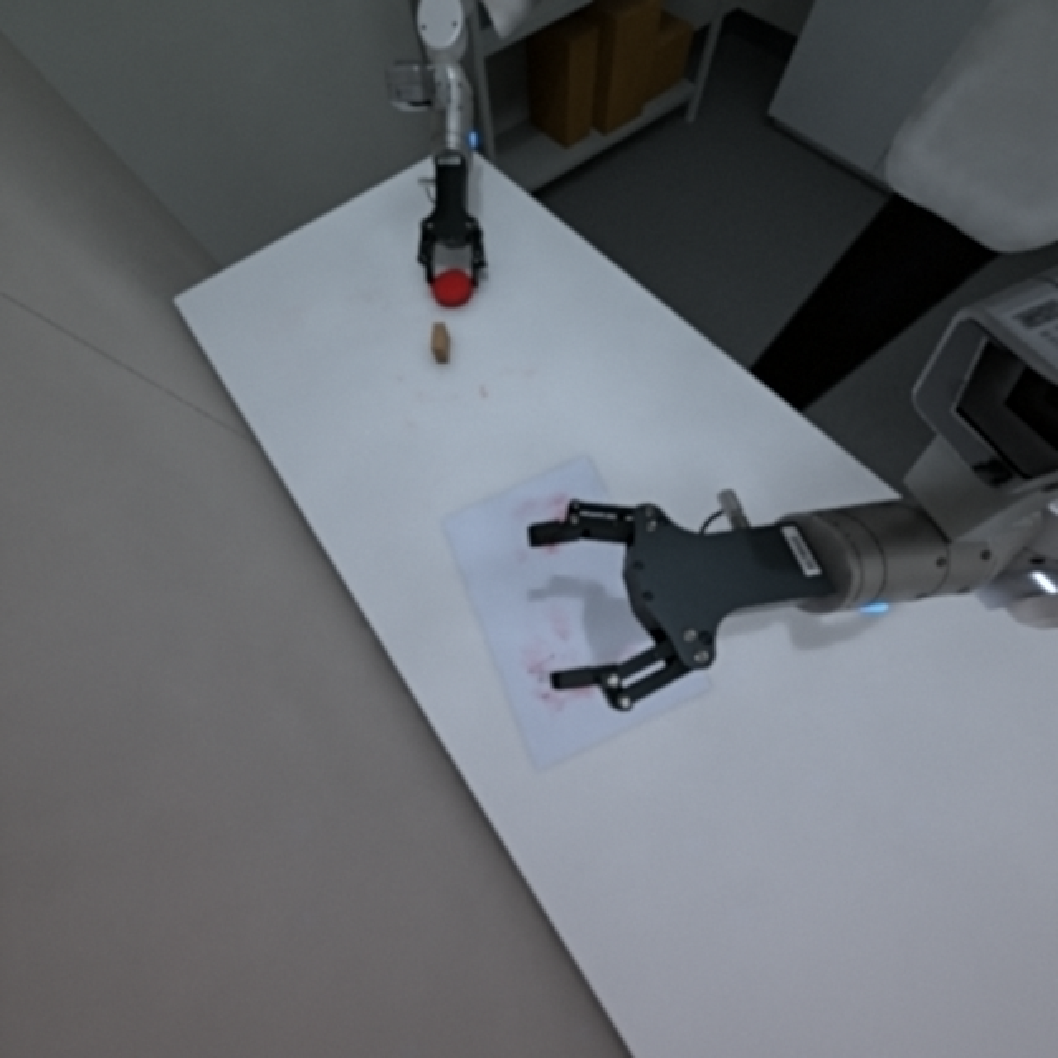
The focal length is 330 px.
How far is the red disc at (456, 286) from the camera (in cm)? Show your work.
Real span ≈ 6.1 cm
Endpoints: (433, 295), (471, 282)
Apparent span = √((471 - 433)² + (295 - 282)²) = 40 px
Depth = focal length × real span / apparent span = 330 × 6.1 / 40 = 50.3 cm
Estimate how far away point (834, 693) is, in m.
0.341
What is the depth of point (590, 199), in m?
1.599
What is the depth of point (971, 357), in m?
0.085
